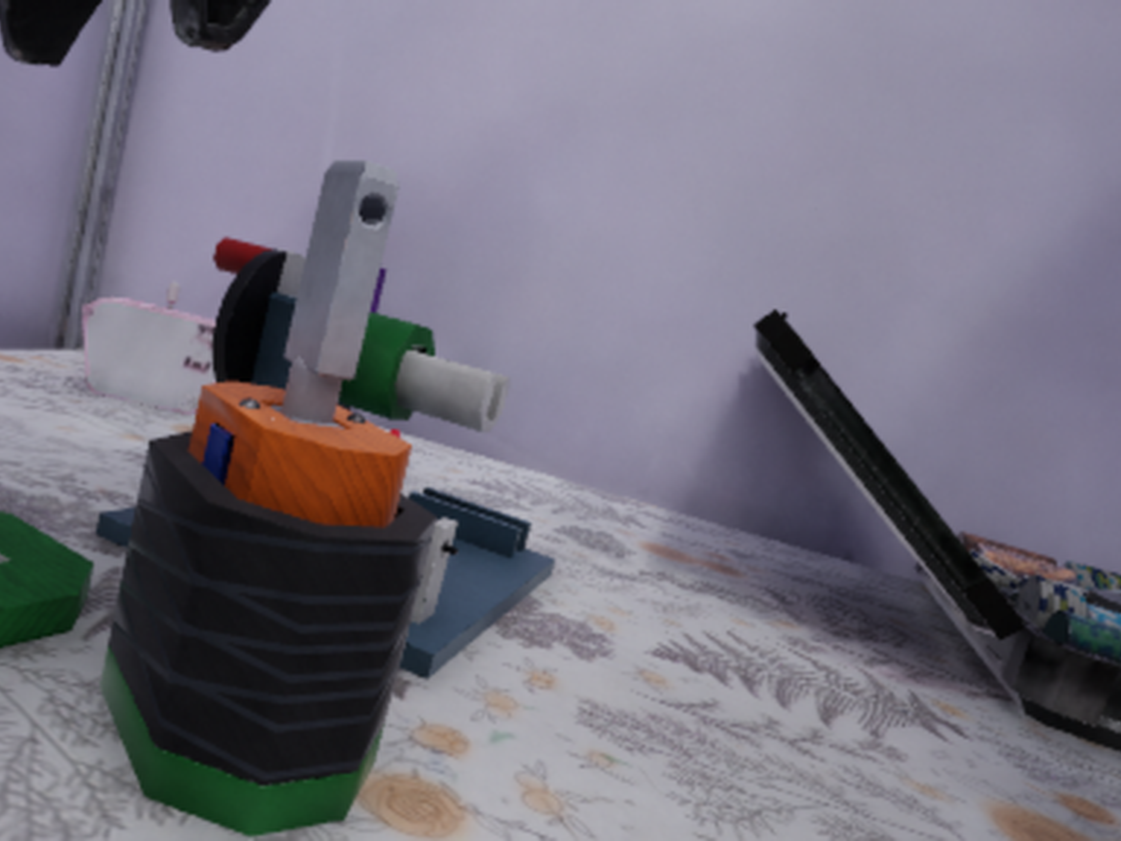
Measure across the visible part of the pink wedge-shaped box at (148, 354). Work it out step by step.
Actual size ≈ 8.1 cm
Opposite edges: (148, 303), (148, 405)
Apparent size = 405 - 303 = 102 px
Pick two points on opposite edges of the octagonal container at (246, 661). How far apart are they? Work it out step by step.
Actual size ≈ 8.1 cm
Opposite edges: (206, 820), (284, 514)
Apparent size = √((284 - 206)² + (820 - 514)²) = 316 px
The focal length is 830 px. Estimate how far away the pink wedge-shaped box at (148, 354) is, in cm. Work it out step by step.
Distance = focal length · actual size / apparent size = 830 · 8.1 / 102 = 65.9 cm
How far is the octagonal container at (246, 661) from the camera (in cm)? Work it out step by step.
Distance = focal length · actual size / apparent size = 830 · 8.1 / 316 = 21.3 cm
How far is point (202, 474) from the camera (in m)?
0.219
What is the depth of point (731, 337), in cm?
78.9
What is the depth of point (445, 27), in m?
0.815
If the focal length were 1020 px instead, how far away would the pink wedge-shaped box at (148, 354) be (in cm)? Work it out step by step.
Distance = focal length · actual size / apparent size = 1020 · 8.1 / 102 = 81.0 cm
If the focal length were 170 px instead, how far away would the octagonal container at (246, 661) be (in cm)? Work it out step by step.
Distance = focal length · actual size / apparent size = 170 · 8.1 / 316 = 4.4 cm
